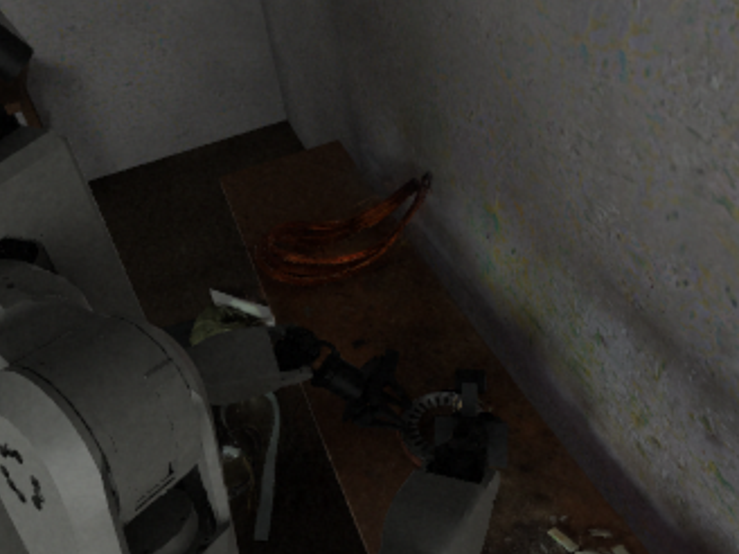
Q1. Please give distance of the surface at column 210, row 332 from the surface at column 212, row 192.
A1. Approximately 0.91 meters

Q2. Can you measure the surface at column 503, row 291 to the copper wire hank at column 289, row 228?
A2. Approximately 0.56 meters

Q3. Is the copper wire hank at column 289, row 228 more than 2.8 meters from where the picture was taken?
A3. No

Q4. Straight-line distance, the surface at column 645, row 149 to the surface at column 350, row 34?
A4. Approximately 1.13 meters

